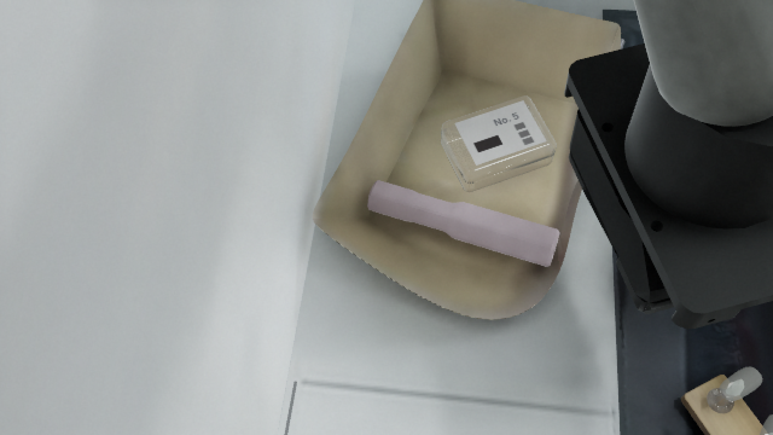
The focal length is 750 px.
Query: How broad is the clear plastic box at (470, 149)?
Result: The clear plastic box at (470, 149) measures 5.8 cm across.
